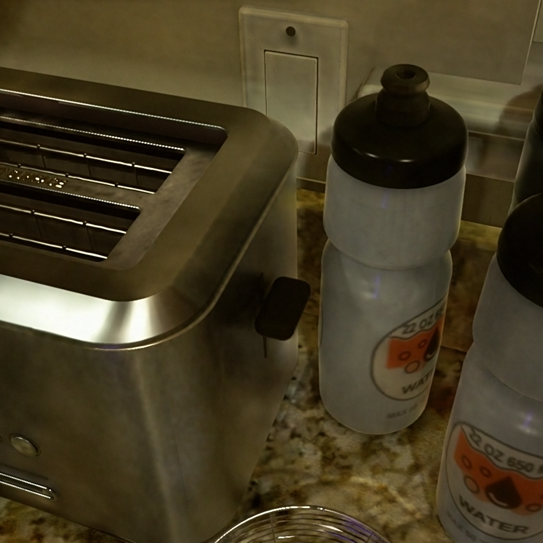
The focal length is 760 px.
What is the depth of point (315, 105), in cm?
47.1
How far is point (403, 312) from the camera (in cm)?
41.0
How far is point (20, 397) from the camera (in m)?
0.356
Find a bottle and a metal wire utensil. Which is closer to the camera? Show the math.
Bottle: at (367, 362), depth ≈ 43.9 cm
Metal wire utensil: at (222, 538), depth ≈ 37.7 cm
Depths: 37.7 < 43.9
Closer to the camera: metal wire utensil
